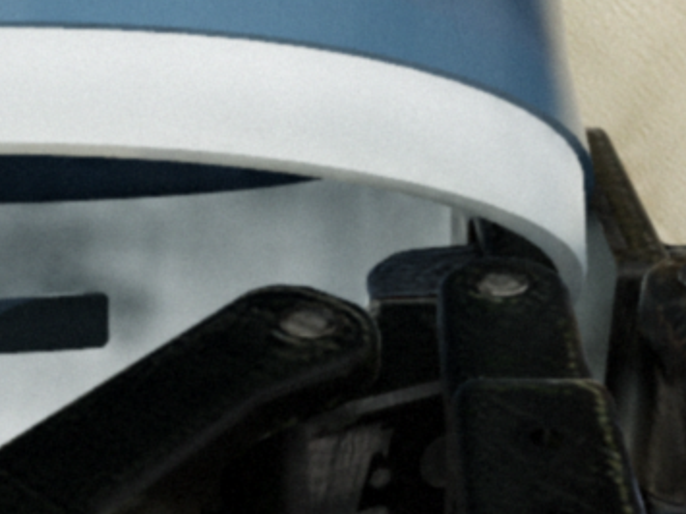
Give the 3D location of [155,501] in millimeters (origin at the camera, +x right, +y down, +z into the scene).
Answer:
(-14, 18, 104)

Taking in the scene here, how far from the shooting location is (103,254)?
0.739 ft

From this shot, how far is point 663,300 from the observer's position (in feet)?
0.411

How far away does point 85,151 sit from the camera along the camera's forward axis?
97mm

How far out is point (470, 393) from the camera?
10.4 cm

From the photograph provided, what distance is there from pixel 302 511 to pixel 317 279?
9.3cm

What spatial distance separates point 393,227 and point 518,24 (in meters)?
0.087

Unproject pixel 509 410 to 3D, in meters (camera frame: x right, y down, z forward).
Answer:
(0.012, 0.011, 0.102)

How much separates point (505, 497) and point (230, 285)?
13.2 centimetres

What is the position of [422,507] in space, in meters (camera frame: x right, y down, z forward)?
(0.007, 0.022, 0.128)

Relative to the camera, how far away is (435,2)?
0.111 meters

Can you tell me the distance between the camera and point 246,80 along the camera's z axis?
0.100 meters

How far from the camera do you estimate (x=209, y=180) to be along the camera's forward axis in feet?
0.749

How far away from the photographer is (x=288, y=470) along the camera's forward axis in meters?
0.122

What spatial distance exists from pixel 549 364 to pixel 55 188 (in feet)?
0.435

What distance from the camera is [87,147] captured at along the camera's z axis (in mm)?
97

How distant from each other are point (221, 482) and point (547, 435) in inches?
1.57

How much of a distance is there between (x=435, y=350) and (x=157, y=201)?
0.108 m
